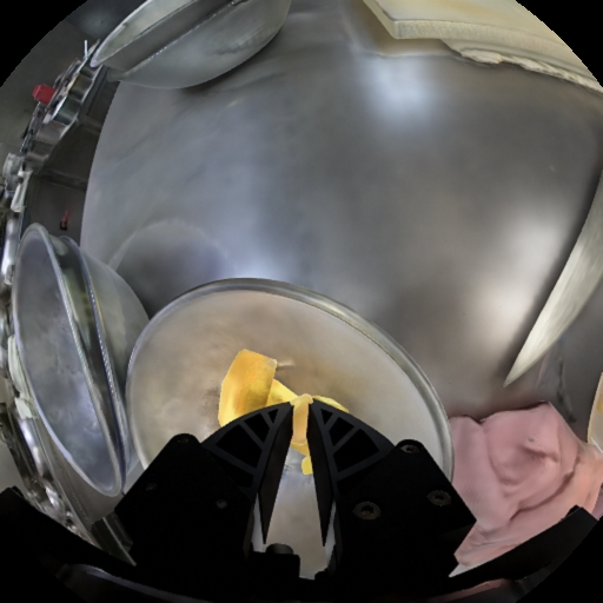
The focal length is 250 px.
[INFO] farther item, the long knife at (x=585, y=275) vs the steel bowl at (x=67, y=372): steel bowl
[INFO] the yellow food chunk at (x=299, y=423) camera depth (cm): 10.4
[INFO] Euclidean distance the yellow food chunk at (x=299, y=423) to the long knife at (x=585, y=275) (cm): 19.2
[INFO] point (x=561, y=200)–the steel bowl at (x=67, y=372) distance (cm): 48.6
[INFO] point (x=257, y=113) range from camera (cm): 16.4
